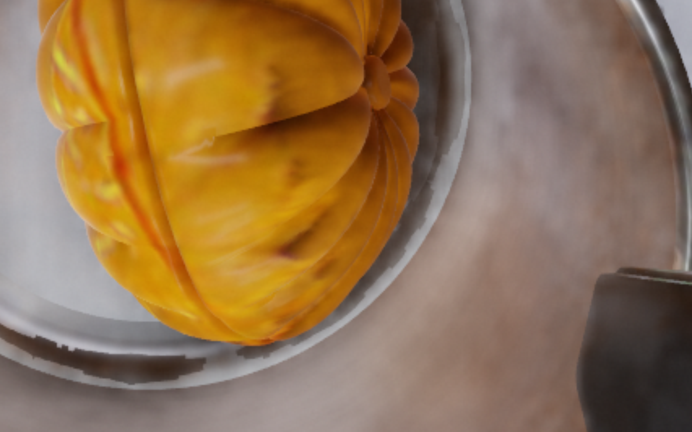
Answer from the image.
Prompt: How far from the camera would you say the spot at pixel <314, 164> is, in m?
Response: ~0.138 m

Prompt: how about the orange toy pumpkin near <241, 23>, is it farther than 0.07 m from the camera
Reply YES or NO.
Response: YES

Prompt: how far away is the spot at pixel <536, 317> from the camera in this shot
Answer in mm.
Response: ~159 mm

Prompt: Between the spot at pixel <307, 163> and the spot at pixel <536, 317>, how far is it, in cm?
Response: ~3.7 cm

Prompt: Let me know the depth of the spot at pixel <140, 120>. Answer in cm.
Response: ~13.5 cm

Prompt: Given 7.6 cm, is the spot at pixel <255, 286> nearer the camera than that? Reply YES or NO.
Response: NO

